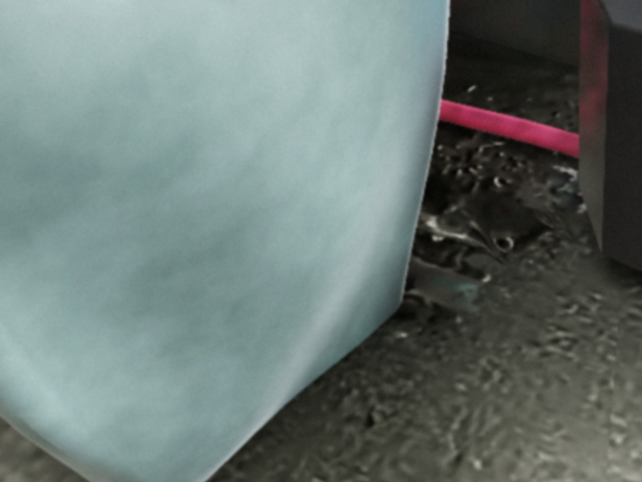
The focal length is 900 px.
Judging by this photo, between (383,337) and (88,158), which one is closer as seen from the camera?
(88,158)

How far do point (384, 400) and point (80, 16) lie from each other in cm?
42.1

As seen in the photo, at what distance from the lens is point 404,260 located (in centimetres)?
72.9

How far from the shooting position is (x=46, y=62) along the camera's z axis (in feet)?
1.191

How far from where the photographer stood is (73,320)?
0.471 m

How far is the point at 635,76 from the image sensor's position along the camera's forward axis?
1.920ft

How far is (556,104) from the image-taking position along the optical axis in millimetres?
935

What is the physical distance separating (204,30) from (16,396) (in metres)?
0.209

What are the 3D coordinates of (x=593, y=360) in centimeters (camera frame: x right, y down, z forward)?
(21.0, 9.2, 68.9)

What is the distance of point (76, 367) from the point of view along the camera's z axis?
19.36 inches

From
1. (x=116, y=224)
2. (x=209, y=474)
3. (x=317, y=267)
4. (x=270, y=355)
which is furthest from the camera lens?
(x=209, y=474)

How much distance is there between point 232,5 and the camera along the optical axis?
1.389 ft

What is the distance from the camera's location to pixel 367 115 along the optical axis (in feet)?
1.723

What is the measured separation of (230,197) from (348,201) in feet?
0.309

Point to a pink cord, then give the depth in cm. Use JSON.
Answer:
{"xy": [482, 122], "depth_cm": 89.3}

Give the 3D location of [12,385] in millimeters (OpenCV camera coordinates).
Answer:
(-155, 72, 459)

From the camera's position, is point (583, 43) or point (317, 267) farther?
point (583, 43)

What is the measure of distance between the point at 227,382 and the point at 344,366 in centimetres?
17.3
